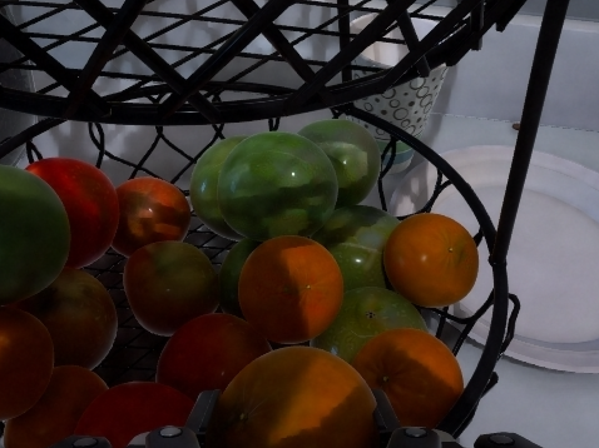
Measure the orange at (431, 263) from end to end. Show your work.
Physical size ≈ 5.2 cm
Edge pixels: (431, 212), (431, 307)
Apparent size = 307 − 212 = 95 px
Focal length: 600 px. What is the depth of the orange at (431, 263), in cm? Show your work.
Depth = focal length × physical size / apparent size = 600 × 5.2 / 95 = 32.8 cm
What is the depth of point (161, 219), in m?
0.389
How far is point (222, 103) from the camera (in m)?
0.134
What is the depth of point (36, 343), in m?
0.285
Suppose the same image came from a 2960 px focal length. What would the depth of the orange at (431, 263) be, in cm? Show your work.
Depth = focal length × physical size / apparent size = 2960 × 5.2 / 95 = 162.0 cm
